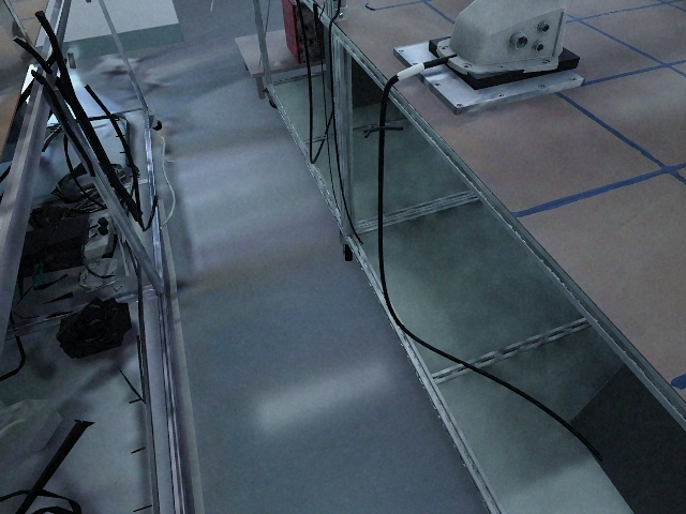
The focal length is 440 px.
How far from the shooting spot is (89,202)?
1.658 meters

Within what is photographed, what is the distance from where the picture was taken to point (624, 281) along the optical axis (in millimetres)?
474

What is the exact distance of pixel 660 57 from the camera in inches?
32.25

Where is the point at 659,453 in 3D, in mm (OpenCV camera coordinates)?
(596, 370, 821)

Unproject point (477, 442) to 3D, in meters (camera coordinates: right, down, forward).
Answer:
(0.324, 0.448, 1.051)

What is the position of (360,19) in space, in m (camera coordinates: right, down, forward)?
(0.040, -0.540, 0.992)

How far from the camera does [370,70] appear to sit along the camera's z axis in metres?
0.906

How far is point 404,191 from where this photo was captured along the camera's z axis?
1.683 metres

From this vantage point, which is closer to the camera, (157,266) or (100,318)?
(100,318)

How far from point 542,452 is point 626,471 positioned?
6.60 inches

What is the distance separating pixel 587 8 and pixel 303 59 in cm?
160.1

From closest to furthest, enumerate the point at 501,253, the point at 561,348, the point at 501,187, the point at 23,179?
the point at 501,187 → the point at 23,179 → the point at 561,348 → the point at 501,253

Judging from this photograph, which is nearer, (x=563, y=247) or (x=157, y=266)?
(x=563, y=247)

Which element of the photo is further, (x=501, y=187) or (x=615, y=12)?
(x=615, y=12)

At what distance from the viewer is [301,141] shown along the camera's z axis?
1910mm

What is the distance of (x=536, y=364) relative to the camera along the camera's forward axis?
1.182 metres

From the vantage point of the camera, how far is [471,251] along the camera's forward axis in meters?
1.464

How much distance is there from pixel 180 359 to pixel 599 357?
1221 mm

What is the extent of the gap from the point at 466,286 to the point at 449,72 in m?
0.750

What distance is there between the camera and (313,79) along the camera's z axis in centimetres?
231.5

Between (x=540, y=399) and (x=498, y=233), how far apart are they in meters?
0.598

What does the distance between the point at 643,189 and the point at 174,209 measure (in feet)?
5.494

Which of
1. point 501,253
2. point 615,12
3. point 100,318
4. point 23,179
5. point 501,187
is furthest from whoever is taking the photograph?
point 501,253
